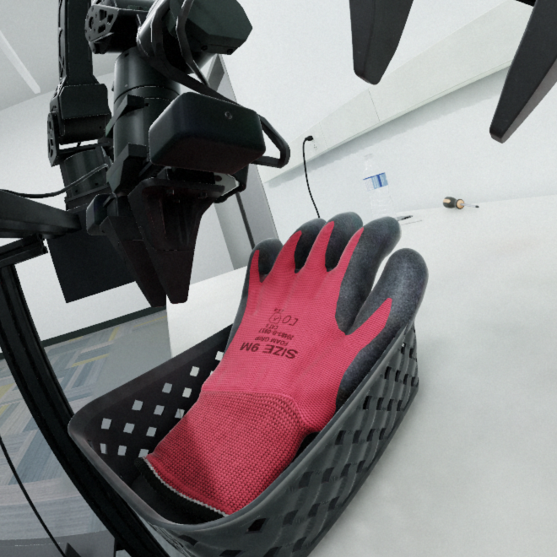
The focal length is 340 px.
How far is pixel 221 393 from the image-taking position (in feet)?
0.637

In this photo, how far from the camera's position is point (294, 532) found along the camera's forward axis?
0.337 ft

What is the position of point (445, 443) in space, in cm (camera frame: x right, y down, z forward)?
(8.8, 8.8, 15.1)

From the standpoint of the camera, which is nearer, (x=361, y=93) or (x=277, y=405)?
(x=277, y=405)

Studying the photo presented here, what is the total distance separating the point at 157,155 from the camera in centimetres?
16.1

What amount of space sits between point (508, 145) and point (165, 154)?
805 mm

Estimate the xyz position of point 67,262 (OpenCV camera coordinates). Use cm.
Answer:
(-25.5, -1.3, 35.8)

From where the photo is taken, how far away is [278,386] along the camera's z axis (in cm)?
17.8

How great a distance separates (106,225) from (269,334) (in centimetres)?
14.2

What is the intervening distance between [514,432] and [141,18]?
0.351m

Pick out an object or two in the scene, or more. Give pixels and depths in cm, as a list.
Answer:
- clear water bottle (378, 186): 84.8 cm
- dark grey basket (303, 500): 10.6 cm

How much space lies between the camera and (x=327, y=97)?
47.98 inches

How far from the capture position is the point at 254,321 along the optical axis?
23.1cm

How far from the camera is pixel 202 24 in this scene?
157 mm

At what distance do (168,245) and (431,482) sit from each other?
0.639 feet

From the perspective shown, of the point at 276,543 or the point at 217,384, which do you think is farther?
the point at 217,384

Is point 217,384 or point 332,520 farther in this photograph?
point 217,384

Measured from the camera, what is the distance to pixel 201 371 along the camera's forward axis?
23.0 centimetres
